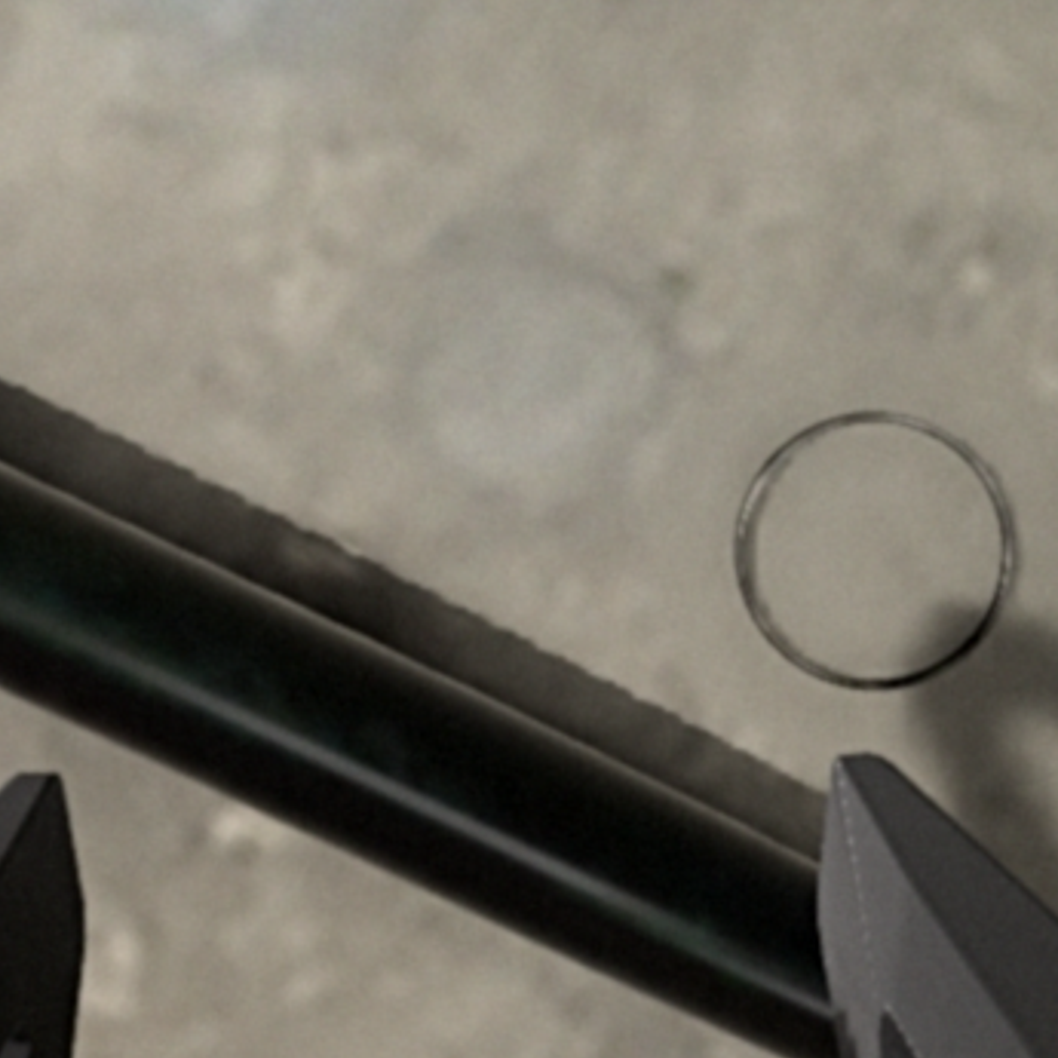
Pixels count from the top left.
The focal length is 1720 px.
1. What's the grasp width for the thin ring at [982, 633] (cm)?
It measures about 3.7 cm.
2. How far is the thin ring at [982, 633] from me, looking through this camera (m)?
Its depth is about 0.228 m.
